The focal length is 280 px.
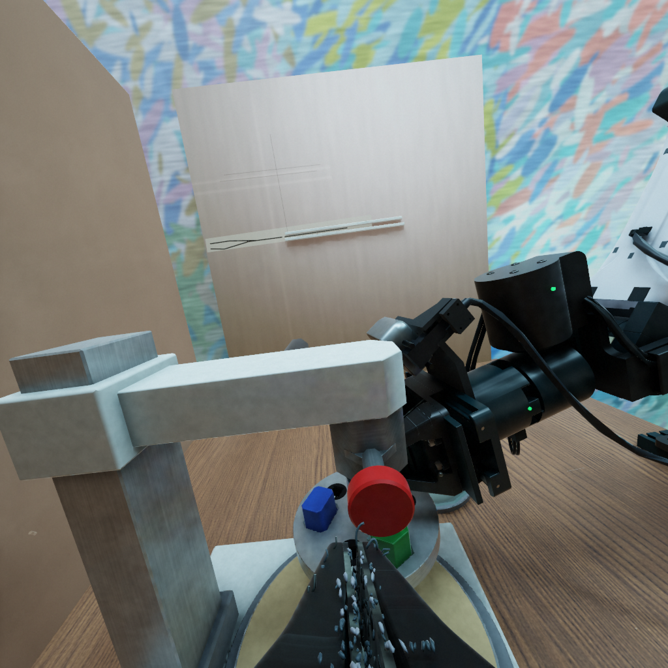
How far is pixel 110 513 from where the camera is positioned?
14.4cm

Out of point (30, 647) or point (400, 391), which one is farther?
point (30, 647)

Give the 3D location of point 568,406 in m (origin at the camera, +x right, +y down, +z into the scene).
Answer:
(0.184, 0.057, 0.219)

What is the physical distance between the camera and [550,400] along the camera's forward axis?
0.686 feet

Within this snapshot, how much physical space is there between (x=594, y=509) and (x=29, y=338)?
2.158 feet

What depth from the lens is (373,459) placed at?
0.428 ft

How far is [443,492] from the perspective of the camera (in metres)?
0.199

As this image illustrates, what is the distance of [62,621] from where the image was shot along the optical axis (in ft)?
0.922

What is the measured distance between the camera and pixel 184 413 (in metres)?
0.136

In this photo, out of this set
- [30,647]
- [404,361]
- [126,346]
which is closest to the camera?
[126,346]

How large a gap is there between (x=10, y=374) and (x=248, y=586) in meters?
0.303

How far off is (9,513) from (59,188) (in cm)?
37.7

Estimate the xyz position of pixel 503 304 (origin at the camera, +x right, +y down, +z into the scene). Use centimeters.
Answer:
(12.7, -2.2, 20.8)

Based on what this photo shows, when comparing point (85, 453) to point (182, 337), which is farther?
point (182, 337)

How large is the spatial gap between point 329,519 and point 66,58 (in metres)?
0.719

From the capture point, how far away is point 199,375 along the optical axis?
144 mm

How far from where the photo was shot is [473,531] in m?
0.318

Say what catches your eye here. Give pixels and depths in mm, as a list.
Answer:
- machine (165, 598): 159 mm
